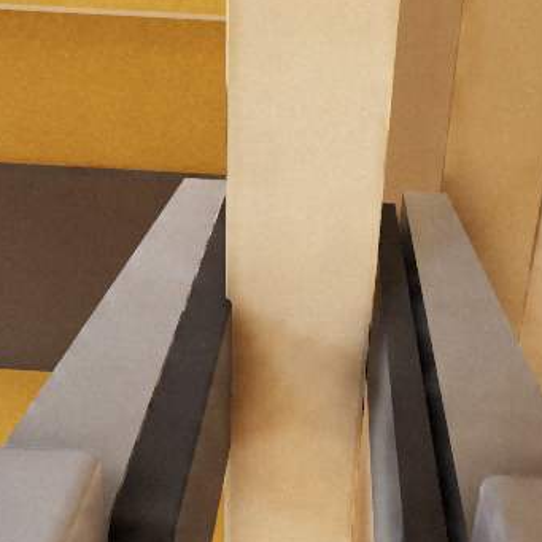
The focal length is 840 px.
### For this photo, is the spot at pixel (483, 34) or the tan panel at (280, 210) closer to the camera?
the tan panel at (280, 210)

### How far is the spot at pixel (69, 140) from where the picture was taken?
53.9 cm

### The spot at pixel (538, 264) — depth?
8.7 cm

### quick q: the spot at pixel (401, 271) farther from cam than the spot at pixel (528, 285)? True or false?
false

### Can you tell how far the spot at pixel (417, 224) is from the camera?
7.1 cm

